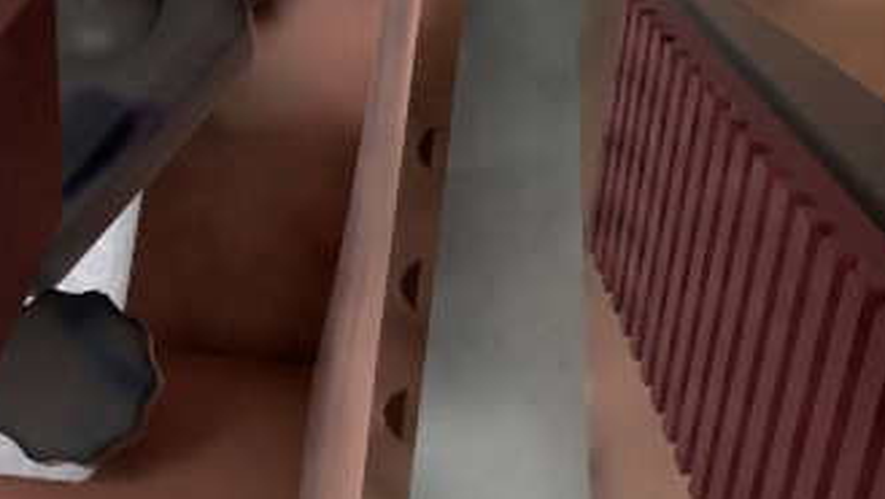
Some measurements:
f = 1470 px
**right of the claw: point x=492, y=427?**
Yes.

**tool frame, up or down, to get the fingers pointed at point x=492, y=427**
down

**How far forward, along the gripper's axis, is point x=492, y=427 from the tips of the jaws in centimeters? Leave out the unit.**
14.9

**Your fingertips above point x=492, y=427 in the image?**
Yes.

